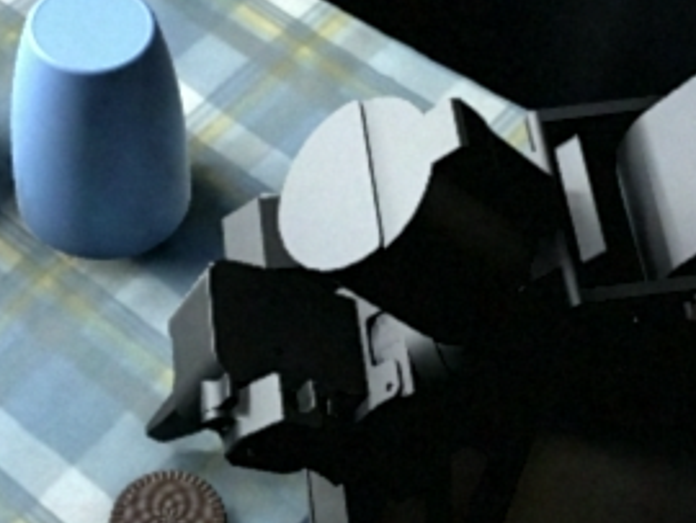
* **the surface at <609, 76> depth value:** 49 inches
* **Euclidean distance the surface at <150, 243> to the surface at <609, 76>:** 24 inches
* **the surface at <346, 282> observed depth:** 19 inches
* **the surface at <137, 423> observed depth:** 26 inches
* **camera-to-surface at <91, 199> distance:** 27 inches
